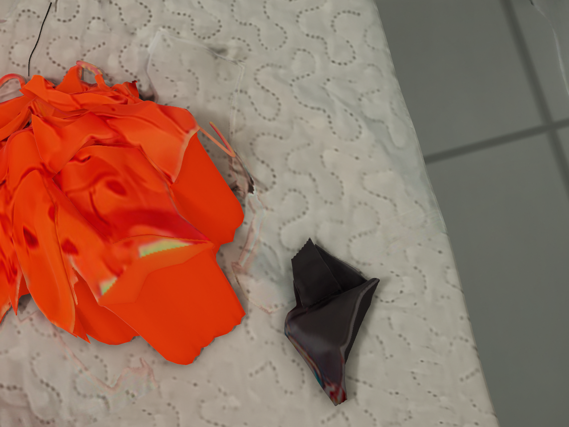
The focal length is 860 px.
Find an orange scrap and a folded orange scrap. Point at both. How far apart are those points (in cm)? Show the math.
Orange scrap: pixel (129, 194), depth ≈ 49.3 cm
Folded orange scrap: pixel (119, 122), depth ≈ 50.7 cm
Difference in the image plane ≈ 4.4 cm
Depth difference = 50.7 - 49.3 = 1.4 cm
Straight-line distance = √(difference in the image plane² + depth difference²) = √(4.4² + 1.4²) = 4.6 cm
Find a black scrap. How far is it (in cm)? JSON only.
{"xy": [339, 319], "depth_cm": 53.0}
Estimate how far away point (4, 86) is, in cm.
55.5
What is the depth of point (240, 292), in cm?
55.1
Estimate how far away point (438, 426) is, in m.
0.550
